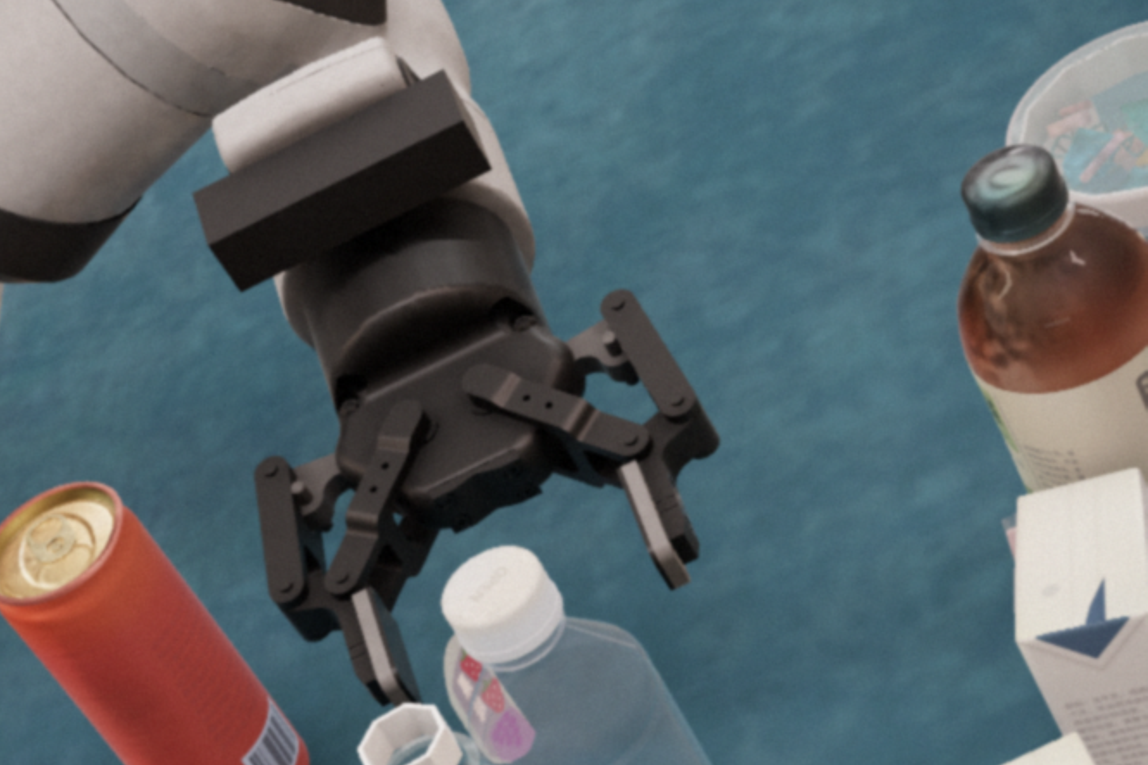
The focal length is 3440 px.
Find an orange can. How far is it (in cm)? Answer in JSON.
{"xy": [220, 717], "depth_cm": 121.6}
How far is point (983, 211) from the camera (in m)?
1.01
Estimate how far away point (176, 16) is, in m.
1.11
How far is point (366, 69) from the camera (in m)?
1.09
